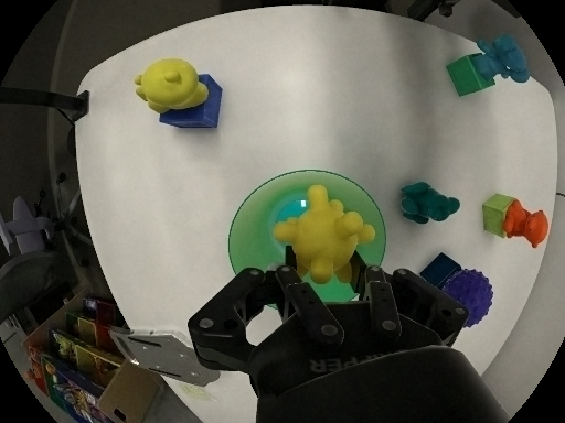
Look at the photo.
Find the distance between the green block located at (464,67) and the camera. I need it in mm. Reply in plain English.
The green block located at (464,67) has a depth from the camera of 177 millimeters.

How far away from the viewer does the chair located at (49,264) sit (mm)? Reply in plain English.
Seen from the camera, the chair located at (49,264) lies at a depth of 543 millimeters.

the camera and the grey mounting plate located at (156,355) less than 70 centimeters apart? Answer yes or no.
Yes

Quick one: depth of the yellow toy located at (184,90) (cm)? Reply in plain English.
The yellow toy located at (184,90) has a depth from the camera of 12.9 centimeters.

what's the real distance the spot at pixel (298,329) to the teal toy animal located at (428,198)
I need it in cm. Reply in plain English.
Taking depth into account, the spot at pixel (298,329) and the teal toy animal located at (428,198) are 23.3 centimeters apart.

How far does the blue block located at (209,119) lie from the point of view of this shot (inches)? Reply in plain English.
The camera is separated from the blue block located at (209,119) by 8.3 inches.

